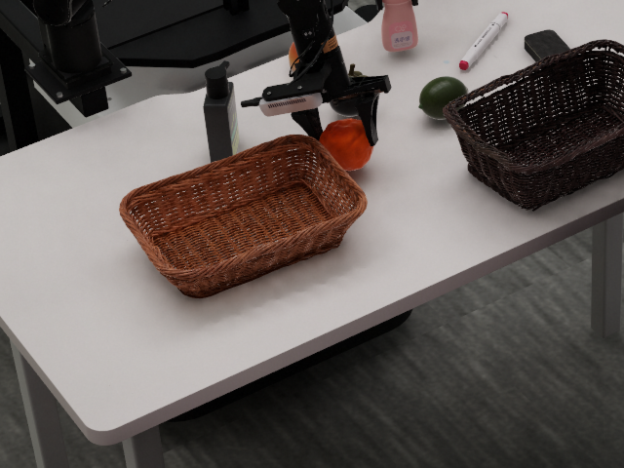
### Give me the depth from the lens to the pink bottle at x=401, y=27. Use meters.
Approximately 3.01m.

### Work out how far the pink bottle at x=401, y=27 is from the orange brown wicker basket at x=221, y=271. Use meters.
Approximately 0.61m.

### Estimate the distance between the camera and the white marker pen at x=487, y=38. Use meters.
Approximately 3.05m.

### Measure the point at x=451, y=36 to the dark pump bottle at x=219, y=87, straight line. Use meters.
Approximately 0.45m.

